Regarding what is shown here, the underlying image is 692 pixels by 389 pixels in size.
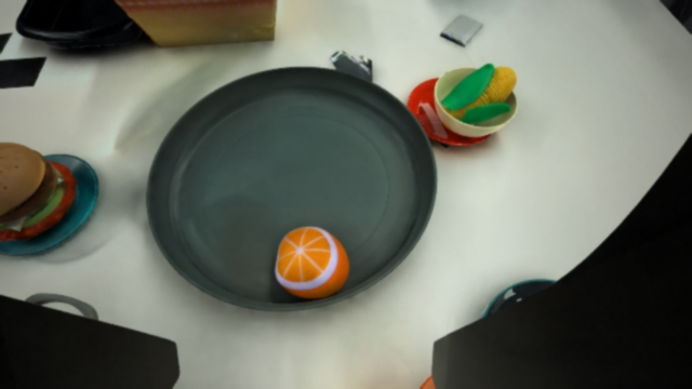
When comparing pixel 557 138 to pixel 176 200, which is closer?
pixel 176 200

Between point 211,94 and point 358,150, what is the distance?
156 millimetres

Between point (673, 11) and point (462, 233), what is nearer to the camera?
point (462, 233)

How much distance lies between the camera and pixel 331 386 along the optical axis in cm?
26.7

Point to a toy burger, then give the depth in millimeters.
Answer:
(17, 225), 298 millimeters

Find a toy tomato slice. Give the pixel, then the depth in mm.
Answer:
(38, 229), 307 mm

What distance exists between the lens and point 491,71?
13.36 inches

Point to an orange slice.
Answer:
[315, 257]

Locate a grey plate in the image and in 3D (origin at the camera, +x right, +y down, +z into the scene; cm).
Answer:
(271, 166), at (-7.2, -2.7, 35.4)

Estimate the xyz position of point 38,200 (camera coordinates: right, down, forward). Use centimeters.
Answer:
(-25.3, 0.5, 30.0)

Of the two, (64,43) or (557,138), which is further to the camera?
(64,43)

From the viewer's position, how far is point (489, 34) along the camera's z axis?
1.524 feet

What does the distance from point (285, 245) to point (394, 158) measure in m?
0.144

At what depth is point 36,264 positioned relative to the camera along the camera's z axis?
0.313 m

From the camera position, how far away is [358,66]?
43.1 centimetres

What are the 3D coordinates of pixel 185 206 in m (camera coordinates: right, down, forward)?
(-0.146, 0.011, 0.332)

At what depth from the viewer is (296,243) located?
0.273m

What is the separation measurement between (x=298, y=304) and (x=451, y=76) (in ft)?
0.895

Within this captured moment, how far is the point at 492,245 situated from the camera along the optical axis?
0.321 meters

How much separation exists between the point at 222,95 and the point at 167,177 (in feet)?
0.328

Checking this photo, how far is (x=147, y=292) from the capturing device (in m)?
0.301
